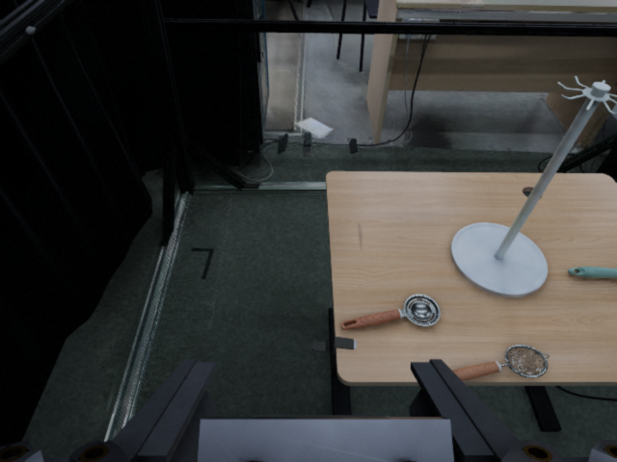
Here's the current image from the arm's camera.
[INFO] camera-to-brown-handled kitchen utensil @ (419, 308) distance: 85cm
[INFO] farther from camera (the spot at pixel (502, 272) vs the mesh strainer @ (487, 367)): the spot at pixel (502, 272)
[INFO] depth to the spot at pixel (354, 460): 4cm
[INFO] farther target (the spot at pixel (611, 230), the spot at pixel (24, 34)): the spot at pixel (611, 230)
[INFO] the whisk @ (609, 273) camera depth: 89cm
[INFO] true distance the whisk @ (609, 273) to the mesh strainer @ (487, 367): 40cm
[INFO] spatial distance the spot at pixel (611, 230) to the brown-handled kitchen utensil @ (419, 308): 56cm
